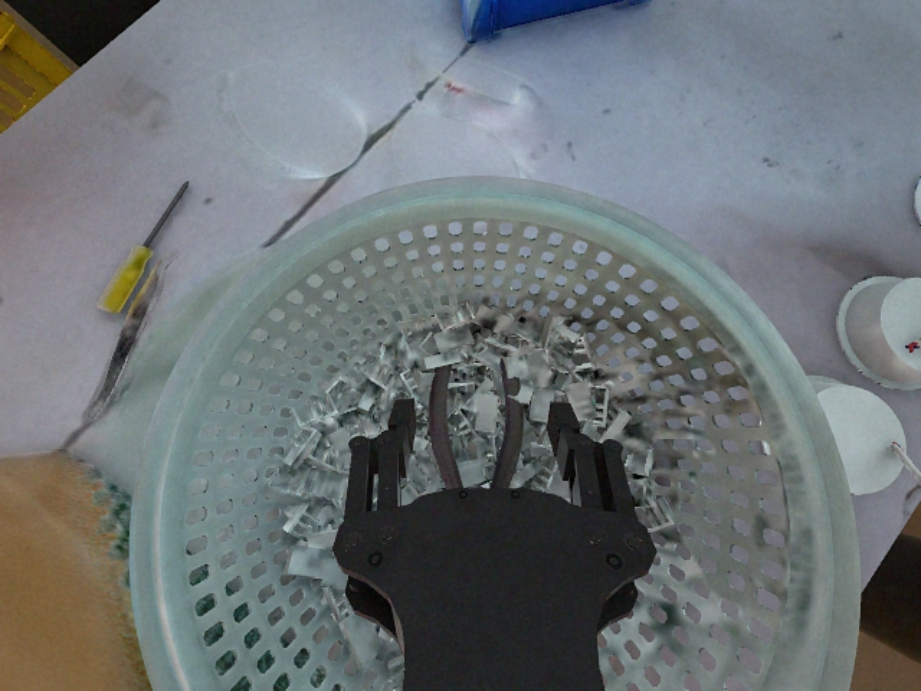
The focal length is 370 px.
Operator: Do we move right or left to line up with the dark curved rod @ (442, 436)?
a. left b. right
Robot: a
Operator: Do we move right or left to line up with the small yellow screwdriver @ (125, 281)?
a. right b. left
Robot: b
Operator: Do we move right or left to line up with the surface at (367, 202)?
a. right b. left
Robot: b
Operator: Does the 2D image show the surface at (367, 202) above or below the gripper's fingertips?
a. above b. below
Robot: a
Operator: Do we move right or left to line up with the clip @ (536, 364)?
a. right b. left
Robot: a
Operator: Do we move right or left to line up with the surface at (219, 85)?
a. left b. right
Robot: a
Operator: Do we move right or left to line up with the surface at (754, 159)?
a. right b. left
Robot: a
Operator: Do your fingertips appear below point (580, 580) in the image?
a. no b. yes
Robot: a
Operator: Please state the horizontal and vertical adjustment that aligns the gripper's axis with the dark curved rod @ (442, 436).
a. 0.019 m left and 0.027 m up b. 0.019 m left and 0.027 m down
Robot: b
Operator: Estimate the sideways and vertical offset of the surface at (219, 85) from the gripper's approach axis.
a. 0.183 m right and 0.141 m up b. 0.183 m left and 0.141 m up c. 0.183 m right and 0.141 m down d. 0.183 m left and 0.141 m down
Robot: b
